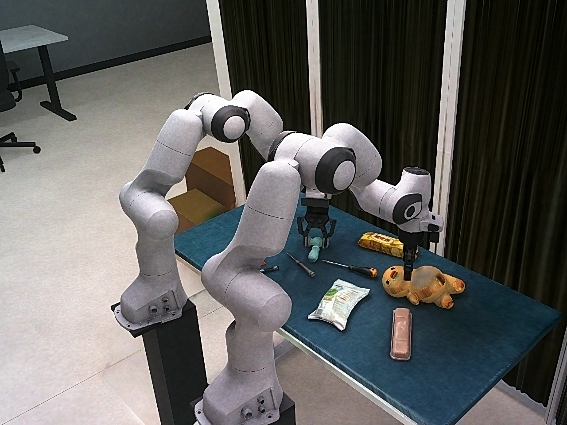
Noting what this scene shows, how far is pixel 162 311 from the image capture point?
5.861 feet

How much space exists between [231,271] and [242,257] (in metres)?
0.04

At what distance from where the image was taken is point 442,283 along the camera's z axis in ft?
5.79

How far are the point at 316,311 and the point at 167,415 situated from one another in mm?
684

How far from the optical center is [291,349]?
2.66m

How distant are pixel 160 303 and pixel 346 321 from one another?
21.71 inches

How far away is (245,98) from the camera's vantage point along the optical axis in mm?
1699

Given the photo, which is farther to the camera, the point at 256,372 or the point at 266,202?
the point at 256,372

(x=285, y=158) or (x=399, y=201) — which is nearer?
(x=285, y=158)

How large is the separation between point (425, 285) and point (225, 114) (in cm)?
76.0

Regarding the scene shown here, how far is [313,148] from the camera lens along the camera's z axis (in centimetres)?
128.1

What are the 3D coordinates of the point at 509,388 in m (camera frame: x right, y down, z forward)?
(0.897, 0.701, 2.376)

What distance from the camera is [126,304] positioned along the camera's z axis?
175.9 cm

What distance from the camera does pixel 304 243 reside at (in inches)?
80.73

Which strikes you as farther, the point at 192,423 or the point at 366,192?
the point at 192,423

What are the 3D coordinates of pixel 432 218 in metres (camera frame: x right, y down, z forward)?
(0.423, 0.018, 1.697)

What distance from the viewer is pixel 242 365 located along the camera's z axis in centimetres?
138.3
